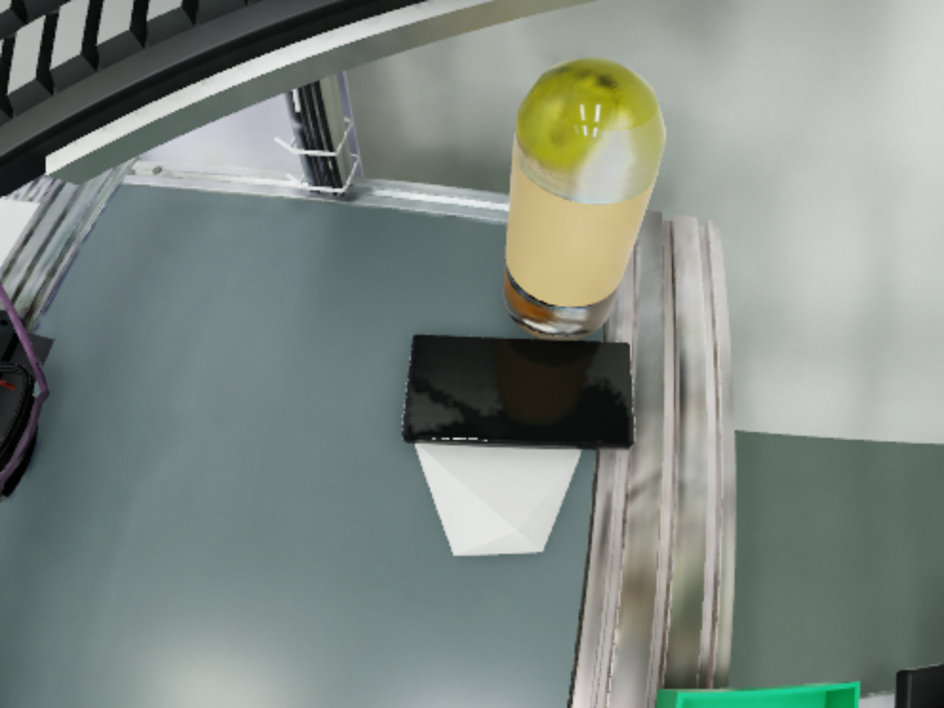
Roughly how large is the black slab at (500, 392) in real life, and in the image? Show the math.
Real size ~ 13.7 cm
Endpoints: (405, 389), (633, 397)
Size in the image = sqrt((633 - 405)**2 + (397 - 389)**2) = 228 px
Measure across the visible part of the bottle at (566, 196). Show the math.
Real size ~ 7.0 cm
Endpoints: (510, 189), (646, 208)
Size in the image = sqrt((646 - 510)**2 + (208 - 189)**2) = 137 px
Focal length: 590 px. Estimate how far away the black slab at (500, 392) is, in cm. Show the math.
Depth = focal length * real size / size in the image = 590 * 13.7 / 228 = 35.5 cm
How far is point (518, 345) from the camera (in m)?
0.367
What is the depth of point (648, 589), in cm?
29.9
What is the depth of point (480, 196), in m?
0.457
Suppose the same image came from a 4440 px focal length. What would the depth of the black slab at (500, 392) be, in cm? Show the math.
Depth = focal length * real size / size in the image = 4440 * 13.7 / 228 = 266.8 cm
